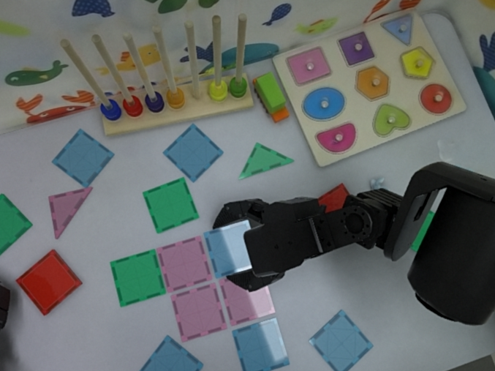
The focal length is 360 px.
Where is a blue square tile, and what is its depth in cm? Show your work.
Position in the image: (257, 341)
Endpoints: (238, 354), (282, 341)
Size in pixels = √((282 - 238)² + (354 - 341)²) = 46 px
Physical size ≈ 7.4 cm
Distance = focal length · physical size / size in pixels = 360 · 7.4 / 46 = 57.9 cm
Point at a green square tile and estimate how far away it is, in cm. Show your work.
Position in the image: (136, 268)
Endpoints: (114, 284), (160, 271)
Size in pixels = √((160 - 114)² + (284 - 271)²) = 48 px
Physical size ≈ 7.6 cm
Distance = focal length · physical size / size in pixels = 360 · 7.6 / 48 = 57.0 cm
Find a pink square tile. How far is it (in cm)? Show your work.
Position in the image: (178, 266)
Endpoints: (177, 242), (190, 286)
Size in pixels = √((190 - 177)² + (286 - 242)²) = 46 px
Physical size ≈ 7.4 cm
Distance = focal length · physical size / size in pixels = 360 · 7.4 / 46 = 57.9 cm
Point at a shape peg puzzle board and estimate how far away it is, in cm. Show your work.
Position in the image: (357, 112)
Endpoints: (293, 113), (440, 55)
Size in pixels = √((440 - 293)² + (113 - 55)²) = 158 px
Physical size ≈ 29.8 cm
Distance = focal length · physical size / size in pixels = 360 · 29.8 / 158 = 67.9 cm
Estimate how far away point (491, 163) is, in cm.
63.8
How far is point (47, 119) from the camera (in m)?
0.639
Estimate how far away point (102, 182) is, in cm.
60.8
